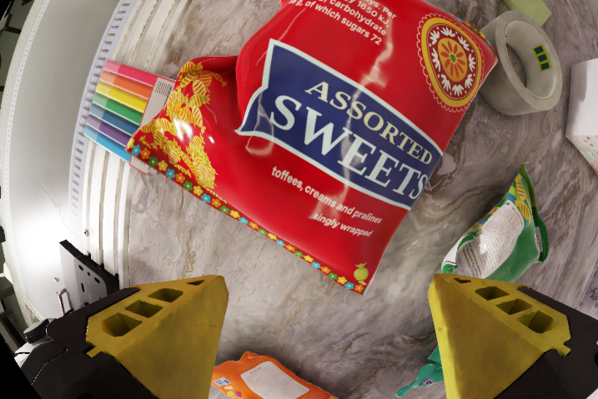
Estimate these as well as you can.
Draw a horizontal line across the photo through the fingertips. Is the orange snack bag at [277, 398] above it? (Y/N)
N.

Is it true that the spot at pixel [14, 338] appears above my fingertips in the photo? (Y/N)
N.

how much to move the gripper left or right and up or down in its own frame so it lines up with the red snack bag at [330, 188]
0.1 centimetres right, then 2.1 centimetres up.

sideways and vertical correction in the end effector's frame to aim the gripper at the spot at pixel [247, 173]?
4.3 centimetres left, then 3.2 centimetres up.

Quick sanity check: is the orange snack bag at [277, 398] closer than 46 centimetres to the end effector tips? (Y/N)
Y.

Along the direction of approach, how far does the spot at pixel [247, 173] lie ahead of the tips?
4.9 centimetres.

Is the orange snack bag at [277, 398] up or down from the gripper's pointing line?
Down.

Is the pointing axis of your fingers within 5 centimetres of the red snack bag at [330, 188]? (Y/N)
Y.

